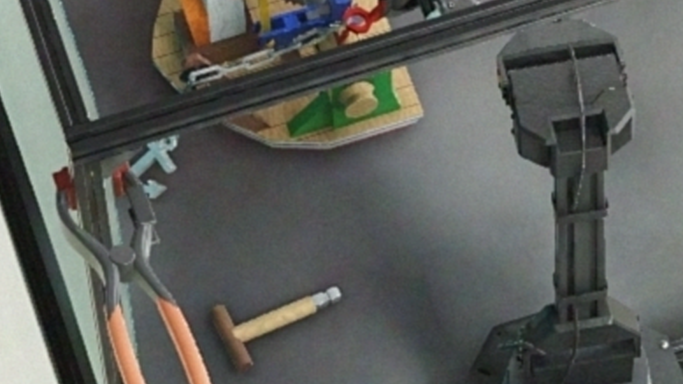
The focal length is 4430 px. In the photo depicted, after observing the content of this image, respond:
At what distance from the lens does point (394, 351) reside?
401.8cm

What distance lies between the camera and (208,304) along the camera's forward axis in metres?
4.044

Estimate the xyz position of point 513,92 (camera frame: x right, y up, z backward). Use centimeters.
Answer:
(14.0, 8.1, -361.0)

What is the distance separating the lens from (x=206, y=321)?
13.240 ft

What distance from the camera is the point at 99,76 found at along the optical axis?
415.7 centimetres

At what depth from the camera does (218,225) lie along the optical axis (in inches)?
160.68

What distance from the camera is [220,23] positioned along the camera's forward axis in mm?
4072

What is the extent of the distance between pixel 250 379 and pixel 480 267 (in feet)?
0.779

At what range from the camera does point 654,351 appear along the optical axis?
3.966m

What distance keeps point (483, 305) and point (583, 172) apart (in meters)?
0.448

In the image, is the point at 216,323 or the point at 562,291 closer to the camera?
the point at 562,291

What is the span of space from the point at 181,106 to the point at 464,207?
1.127 m

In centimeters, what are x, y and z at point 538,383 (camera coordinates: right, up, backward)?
(17.0, -16.6, -383.6)

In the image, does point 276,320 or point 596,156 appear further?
point 276,320

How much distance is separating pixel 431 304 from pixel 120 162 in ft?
3.540

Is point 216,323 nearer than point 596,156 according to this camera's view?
No

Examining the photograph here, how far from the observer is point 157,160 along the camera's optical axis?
13.497 ft
